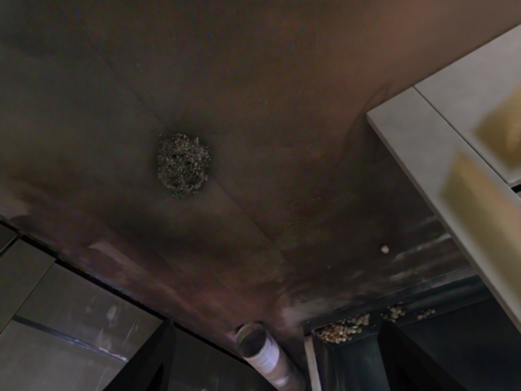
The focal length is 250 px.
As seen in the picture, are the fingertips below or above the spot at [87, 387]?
Above.
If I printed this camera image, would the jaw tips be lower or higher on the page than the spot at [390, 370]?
Higher.
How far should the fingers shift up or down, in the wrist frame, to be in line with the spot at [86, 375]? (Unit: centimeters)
Down by 25.1 centimetres.
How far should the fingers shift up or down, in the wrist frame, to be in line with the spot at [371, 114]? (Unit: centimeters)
Up by 5.6 centimetres.
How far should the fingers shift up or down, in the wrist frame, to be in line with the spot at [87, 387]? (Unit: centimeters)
Down by 25.9 centimetres.
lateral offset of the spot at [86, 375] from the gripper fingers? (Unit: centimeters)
Left by 22.8 centimetres.
